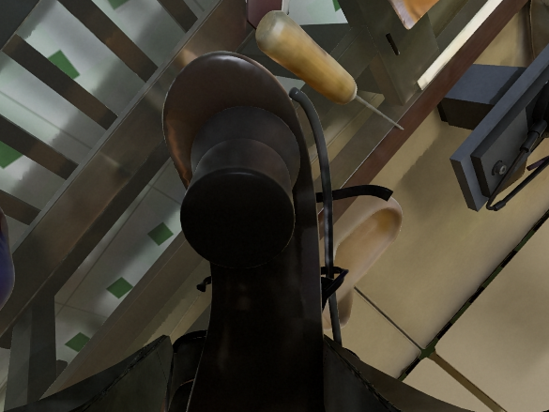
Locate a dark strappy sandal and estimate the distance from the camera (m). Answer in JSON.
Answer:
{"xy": [236, 136], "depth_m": 0.093}

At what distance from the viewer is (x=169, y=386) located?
0.137 meters

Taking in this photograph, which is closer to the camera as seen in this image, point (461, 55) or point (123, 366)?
point (123, 366)

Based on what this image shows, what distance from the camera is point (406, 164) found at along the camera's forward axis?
482mm

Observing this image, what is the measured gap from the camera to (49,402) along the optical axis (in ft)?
0.231

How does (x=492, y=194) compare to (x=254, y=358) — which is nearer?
(x=254, y=358)

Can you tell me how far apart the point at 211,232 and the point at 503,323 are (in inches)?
33.39

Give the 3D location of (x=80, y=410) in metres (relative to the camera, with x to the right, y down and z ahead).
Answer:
(-0.042, 0.044, 0.068)

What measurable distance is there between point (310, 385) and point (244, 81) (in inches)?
4.37

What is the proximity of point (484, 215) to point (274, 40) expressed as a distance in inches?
24.77

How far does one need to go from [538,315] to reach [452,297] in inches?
6.10

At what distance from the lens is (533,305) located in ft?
2.359

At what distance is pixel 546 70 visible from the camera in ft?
1.168

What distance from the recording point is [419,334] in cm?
74.7

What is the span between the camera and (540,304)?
716 millimetres

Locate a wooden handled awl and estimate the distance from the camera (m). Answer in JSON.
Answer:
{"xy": [327, 81], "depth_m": 0.222}

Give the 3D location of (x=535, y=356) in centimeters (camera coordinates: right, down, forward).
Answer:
(51.4, 29.9, 68.2)

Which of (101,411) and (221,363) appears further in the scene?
(221,363)

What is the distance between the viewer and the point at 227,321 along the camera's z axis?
12.9 cm
